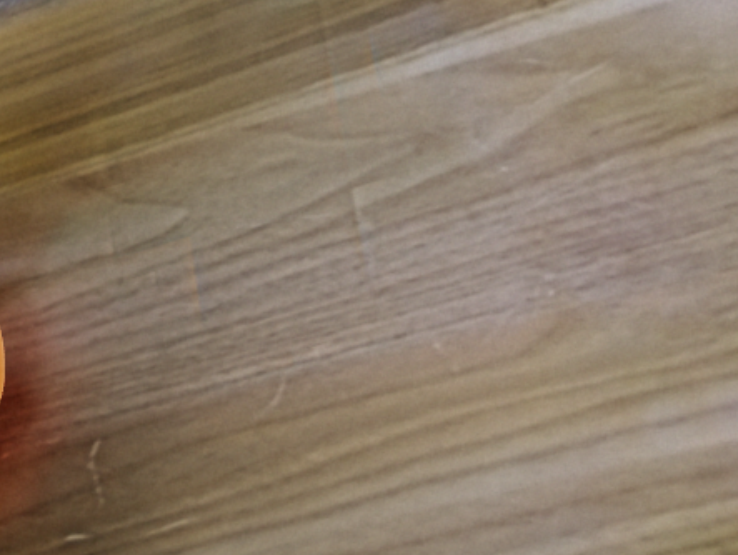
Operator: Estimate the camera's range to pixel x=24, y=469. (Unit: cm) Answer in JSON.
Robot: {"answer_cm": 45.8}
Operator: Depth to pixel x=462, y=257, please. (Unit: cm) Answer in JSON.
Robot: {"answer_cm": 43.8}
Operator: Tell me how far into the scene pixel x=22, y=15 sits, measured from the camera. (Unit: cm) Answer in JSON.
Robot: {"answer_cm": 51.2}
